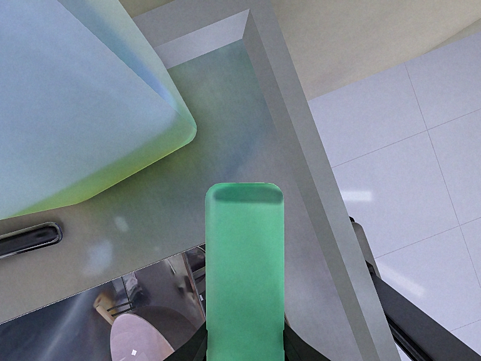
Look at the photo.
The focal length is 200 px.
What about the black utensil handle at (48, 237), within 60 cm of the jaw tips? yes
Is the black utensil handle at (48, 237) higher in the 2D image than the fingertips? yes
